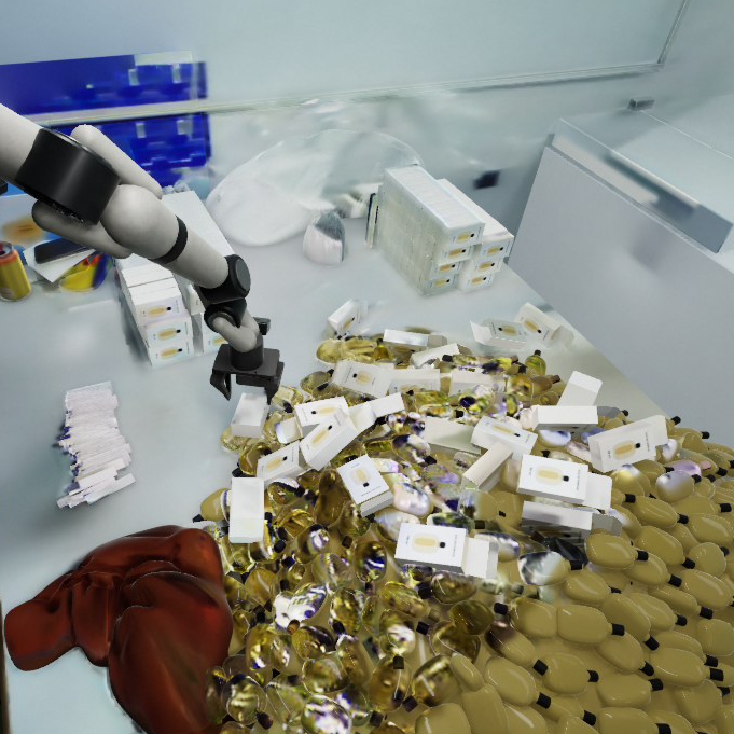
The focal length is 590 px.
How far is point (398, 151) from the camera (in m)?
1.678
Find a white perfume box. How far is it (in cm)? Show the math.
Location: (255, 409)
Endpoints: (235, 411), (265, 420)
Size in the image = √((265 − 235)² + (420 − 411)²) = 31 px
Actual size ≈ 5.7 cm
Depth = focal length × actual size ÷ size in the image = 590 × 5.7 ÷ 31 = 108.5 cm
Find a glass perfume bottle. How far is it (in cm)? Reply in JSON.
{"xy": [234, 559], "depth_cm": 87.6}
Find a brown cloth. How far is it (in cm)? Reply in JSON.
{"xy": [181, 623], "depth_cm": 75.1}
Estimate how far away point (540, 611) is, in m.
0.747
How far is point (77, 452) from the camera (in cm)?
103.2
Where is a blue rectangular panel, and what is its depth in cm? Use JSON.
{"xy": [138, 92], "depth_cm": 143.3}
